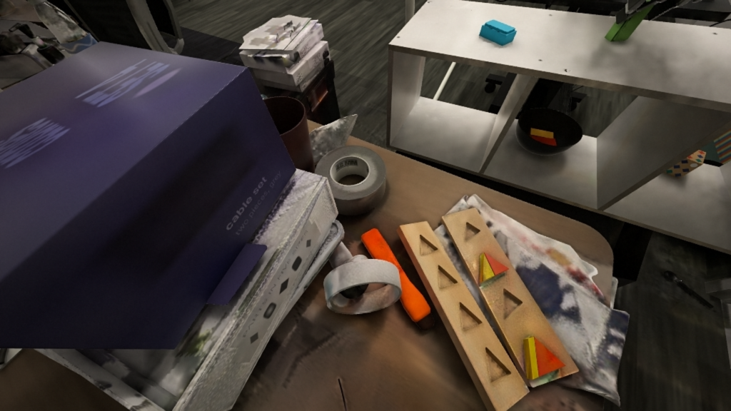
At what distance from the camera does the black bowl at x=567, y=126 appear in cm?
Close to 72 cm.
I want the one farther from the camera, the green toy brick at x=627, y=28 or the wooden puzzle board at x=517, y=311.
The green toy brick.
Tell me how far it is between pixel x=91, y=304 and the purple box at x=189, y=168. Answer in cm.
Roughly 8 cm in a straight line.
